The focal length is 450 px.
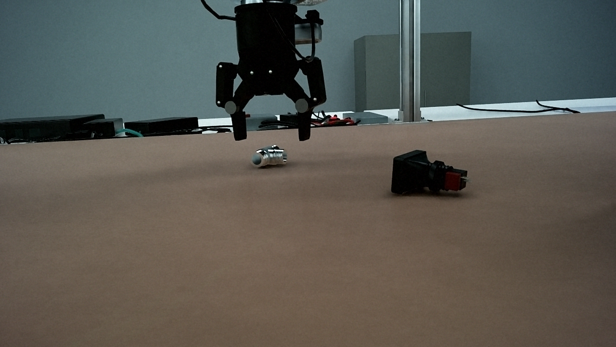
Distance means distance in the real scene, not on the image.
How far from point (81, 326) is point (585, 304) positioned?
23.6cm

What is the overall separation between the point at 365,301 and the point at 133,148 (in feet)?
2.405

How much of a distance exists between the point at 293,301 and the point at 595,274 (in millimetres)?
161

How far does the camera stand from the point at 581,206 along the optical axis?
36.2cm

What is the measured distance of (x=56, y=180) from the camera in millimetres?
574

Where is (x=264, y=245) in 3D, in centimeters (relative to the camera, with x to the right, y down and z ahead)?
(-2.9, 4.9, 30.7)

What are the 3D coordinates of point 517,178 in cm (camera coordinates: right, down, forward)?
(21.8, 0.5, 46.8)

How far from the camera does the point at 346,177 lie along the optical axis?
0.509 metres

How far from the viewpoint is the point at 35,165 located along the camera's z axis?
709 mm

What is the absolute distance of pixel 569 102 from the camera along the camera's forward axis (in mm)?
1645

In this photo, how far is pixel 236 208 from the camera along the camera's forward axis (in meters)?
0.403

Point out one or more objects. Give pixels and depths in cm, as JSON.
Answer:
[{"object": "silver metal fitting", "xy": [267, 155], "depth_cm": 59.2}]

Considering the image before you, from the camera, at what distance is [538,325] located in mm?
195

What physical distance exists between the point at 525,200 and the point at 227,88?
1.296 ft

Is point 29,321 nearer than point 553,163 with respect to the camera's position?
Yes

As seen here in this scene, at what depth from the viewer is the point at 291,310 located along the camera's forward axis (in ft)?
0.714

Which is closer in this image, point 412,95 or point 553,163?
point 553,163

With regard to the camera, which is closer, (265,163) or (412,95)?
(265,163)
